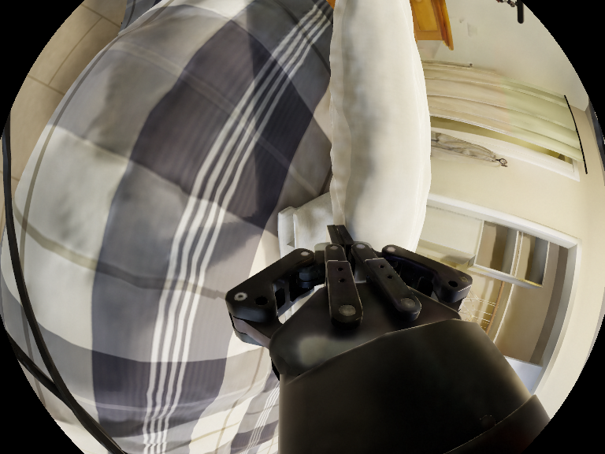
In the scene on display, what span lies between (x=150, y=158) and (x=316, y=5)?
29.9cm

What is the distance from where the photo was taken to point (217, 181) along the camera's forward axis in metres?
0.17

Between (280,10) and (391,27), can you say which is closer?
(391,27)

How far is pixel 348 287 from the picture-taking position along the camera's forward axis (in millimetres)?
86

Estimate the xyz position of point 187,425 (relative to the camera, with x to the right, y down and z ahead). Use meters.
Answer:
(-0.166, 0.286, 0.187)

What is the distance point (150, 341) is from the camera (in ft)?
0.44

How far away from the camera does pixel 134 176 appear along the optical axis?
0.11 metres

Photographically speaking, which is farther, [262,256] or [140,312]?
[262,256]

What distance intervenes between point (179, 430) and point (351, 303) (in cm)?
34.1

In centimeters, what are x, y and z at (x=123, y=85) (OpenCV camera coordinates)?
(-12.3, -9.7, 8.9)

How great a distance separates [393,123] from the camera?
12.4 cm

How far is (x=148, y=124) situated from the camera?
11.1cm

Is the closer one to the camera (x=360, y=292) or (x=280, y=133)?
(x=360, y=292)

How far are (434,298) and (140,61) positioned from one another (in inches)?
9.55

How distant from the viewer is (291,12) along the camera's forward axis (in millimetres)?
162

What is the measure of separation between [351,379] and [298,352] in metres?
0.03

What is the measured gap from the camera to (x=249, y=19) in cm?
13.4
